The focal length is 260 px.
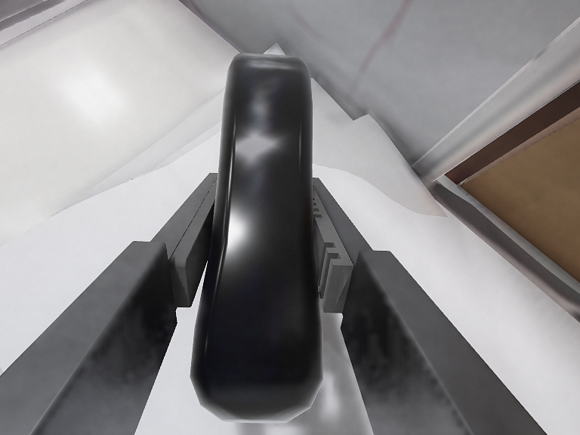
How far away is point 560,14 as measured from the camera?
9.0 centimetres

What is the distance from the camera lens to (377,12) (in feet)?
0.41

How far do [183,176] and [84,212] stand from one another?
0.05 metres

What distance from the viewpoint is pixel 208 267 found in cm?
5.4

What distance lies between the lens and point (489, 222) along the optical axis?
166 millimetres

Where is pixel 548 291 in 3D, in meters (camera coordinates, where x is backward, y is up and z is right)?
(-0.159, -0.042, 0.144)

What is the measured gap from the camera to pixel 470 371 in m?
0.03

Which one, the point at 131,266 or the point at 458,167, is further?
the point at 458,167

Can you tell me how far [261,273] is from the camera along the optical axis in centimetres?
5.3

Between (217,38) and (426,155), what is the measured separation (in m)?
0.19

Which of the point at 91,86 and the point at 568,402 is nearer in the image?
the point at 568,402

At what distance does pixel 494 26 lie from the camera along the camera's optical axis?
0.333 ft

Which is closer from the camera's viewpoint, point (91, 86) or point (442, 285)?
point (442, 285)

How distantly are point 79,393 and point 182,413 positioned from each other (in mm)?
100

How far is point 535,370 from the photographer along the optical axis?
13.5 cm

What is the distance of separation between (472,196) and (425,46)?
0.12 meters

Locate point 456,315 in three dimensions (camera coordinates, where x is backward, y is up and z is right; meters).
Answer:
(-0.139, -0.050, 0.084)
